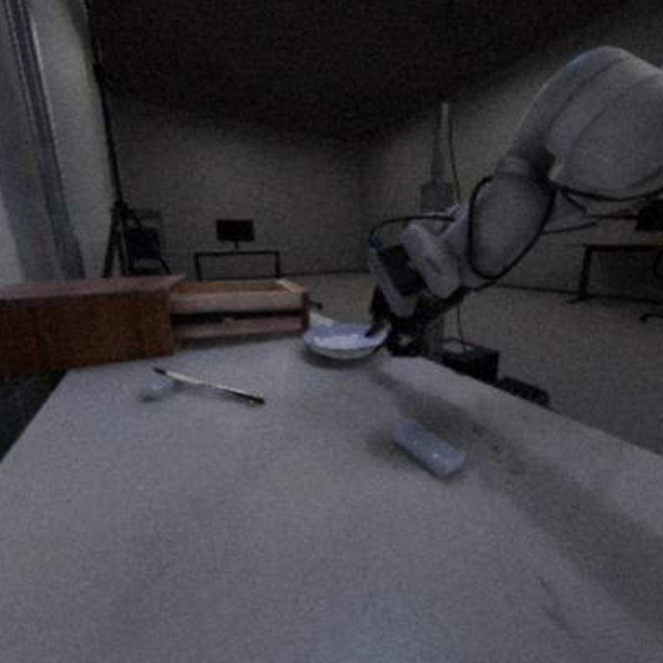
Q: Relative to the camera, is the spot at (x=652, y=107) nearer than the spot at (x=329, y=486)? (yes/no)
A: Yes
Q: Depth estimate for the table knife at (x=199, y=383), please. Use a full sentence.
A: Judging by eye, the table knife at (x=199, y=383) is 45.3 cm from the camera.
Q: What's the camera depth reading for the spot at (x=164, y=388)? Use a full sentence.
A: The camera's distance to the spot at (x=164, y=388) comes out to 44.6 cm.
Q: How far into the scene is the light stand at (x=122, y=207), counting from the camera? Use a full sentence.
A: Along the camera's viewing axis, the light stand at (x=122, y=207) is 103.2 cm out.
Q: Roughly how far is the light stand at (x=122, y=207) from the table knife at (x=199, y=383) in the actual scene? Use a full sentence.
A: The table knife at (x=199, y=383) lies at a distance from the light stand at (x=122, y=207) of about 98.9 cm.
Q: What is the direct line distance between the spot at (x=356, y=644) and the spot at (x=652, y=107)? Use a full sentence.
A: The distance of the spot at (x=356, y=644) from the spot at (x=652, y=107) is about 37.2 cm.
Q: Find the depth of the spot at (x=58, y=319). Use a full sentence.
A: From where the picture was taken, the spot at (x=58, y=319) is about 51.4 cm away.
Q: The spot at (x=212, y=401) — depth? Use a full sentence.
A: Judging by eye, the spot at (x=212, y=401) is 42.9 cm from the camera.
